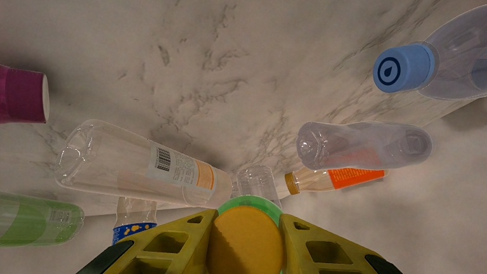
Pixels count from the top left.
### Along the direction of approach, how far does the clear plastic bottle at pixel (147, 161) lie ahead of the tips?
7.4 centimetres.

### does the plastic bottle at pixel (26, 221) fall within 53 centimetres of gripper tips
Yes.

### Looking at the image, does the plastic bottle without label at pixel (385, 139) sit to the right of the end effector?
Yes.

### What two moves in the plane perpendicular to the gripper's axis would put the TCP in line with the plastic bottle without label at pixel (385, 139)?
Right by 15.8 centimetres, down by 2.9 centimetres.

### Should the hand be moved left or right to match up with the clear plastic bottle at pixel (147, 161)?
Left.

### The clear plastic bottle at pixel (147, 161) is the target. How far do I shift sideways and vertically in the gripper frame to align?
Left by 8.9 centimetres, down by 1.9 centimetres.

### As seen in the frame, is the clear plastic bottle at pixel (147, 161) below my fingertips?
No.

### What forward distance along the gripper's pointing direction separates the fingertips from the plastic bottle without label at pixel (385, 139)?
15.3 centimetres.

